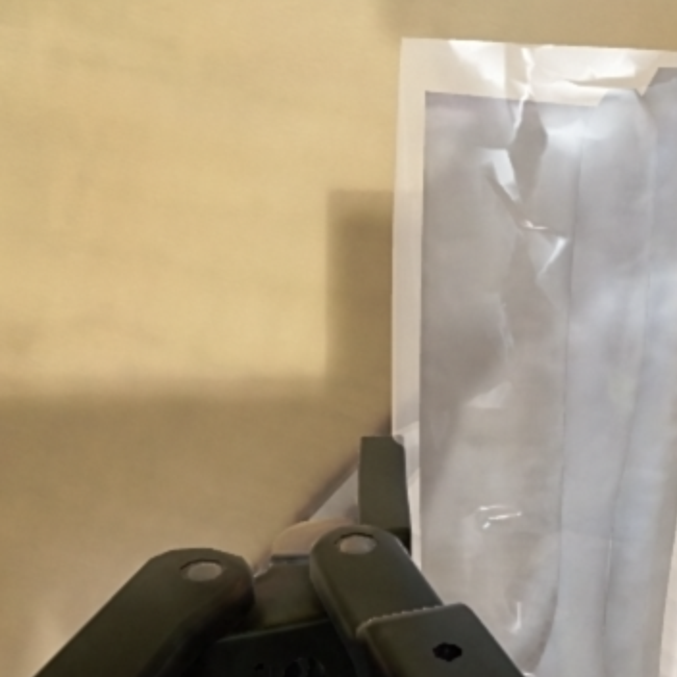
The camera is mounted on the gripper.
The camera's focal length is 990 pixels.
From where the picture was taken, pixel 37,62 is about 222 mm away.
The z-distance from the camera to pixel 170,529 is 251 mm.
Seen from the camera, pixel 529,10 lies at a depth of 216 mm.
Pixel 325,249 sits 231 mm from the camera.
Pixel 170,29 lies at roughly 219 mm from the camera.
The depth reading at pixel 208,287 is 234 mm.
